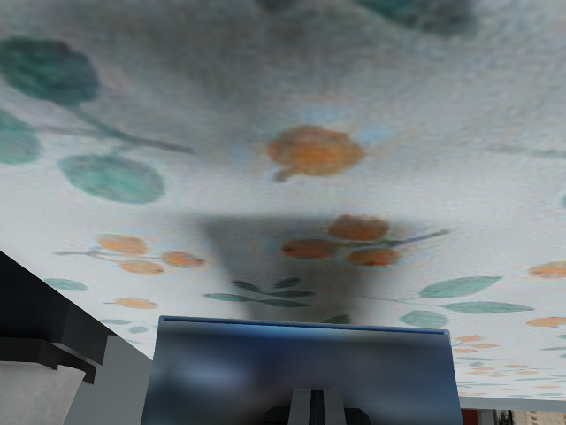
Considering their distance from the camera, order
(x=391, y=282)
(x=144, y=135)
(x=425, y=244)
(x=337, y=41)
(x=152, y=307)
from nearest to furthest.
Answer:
(x=337, y=41) → (x=144, y=135) → (x=425, y=244) → (x=391, y=282) → (x=152, y=307)

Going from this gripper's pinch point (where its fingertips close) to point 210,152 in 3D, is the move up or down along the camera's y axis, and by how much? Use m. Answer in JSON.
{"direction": "up", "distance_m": 0.077}

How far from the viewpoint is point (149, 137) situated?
0.135 meters

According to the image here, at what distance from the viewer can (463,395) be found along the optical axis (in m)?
0.687

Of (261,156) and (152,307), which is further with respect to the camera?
(152,307)

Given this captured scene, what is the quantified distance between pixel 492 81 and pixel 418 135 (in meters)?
0.024

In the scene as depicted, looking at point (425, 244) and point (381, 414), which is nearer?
point (381, 414)

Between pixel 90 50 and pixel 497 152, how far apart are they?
0.324 feet

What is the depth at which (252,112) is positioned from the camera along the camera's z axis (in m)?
0.122

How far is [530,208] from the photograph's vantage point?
16.1 cm

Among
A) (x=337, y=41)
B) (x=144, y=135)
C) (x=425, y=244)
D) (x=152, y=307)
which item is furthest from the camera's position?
(x=152, y=307)

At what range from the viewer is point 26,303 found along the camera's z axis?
464mm

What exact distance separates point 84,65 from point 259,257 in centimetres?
12.1

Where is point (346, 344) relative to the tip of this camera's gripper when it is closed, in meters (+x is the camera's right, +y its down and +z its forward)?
(0.010, -0.020, 0.017)

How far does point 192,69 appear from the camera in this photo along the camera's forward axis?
110mm

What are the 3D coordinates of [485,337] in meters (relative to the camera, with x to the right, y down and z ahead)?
(0.135, 0.084, 0.342)

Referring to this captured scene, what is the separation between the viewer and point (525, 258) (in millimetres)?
201

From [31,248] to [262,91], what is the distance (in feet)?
0.494

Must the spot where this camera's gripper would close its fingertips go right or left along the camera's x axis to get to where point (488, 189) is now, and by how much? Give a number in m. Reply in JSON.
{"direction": "right", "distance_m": 0.051}

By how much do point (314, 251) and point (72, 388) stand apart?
1.284ft

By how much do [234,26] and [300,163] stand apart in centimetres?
5.2

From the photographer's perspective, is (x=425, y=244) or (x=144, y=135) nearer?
(x=144, y=135)

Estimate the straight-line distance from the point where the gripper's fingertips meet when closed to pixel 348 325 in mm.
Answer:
35

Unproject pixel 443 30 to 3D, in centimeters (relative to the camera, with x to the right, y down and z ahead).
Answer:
(3.0, -3.4, 9.5)

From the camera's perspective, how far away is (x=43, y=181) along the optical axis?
0.532ft

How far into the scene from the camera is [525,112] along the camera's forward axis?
0.116 metres

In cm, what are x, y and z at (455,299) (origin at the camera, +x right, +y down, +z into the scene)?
(8.8, 4.4, 26.1)
